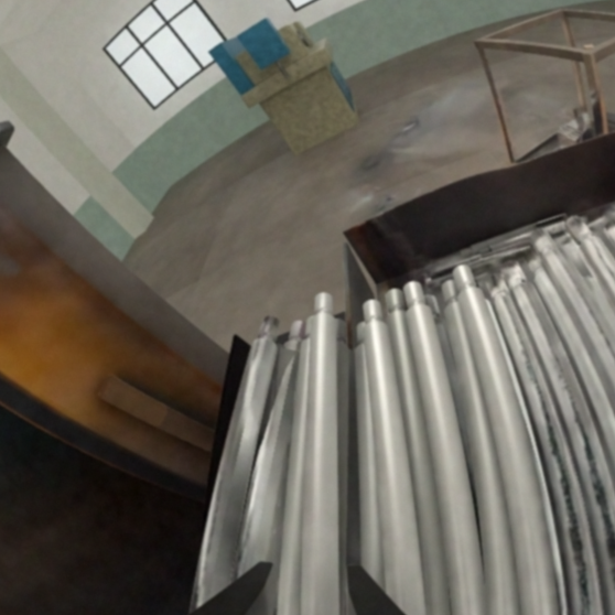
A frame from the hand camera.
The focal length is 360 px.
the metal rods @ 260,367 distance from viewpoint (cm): 16.5
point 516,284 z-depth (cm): 14.4
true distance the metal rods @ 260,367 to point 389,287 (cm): 39.0
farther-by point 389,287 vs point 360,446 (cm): 38.0
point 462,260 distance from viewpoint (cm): 47.8
